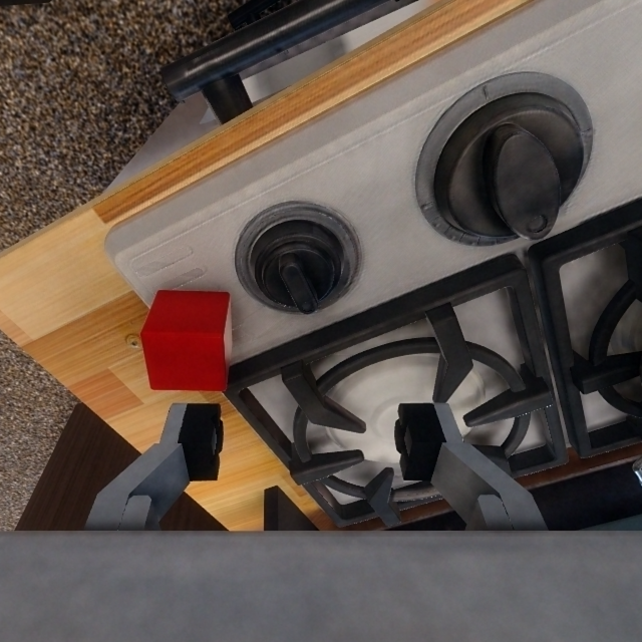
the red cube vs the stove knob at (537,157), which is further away The red cube, it's more distant.
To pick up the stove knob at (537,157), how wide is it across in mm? Maybe 46 mm.
